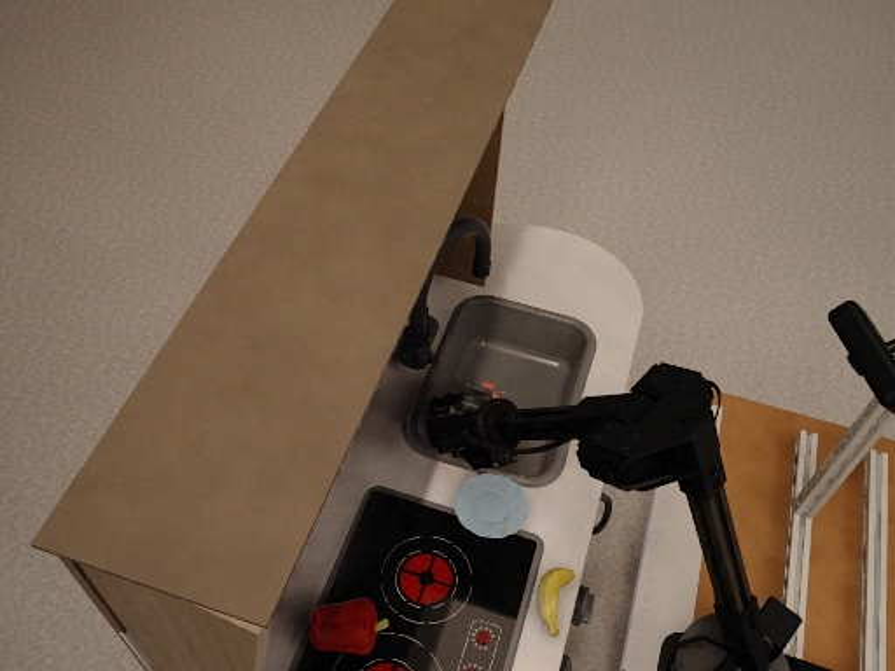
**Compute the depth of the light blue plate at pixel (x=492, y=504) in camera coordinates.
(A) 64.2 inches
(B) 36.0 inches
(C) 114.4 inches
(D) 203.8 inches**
(B)

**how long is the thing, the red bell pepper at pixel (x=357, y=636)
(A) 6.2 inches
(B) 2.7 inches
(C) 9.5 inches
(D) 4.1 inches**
(B)

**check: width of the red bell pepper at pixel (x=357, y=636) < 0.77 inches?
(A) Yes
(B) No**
(B)

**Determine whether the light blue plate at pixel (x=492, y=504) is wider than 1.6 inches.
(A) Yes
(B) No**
(A)

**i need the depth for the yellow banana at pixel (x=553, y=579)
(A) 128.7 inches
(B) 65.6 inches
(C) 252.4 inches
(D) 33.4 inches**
(D)

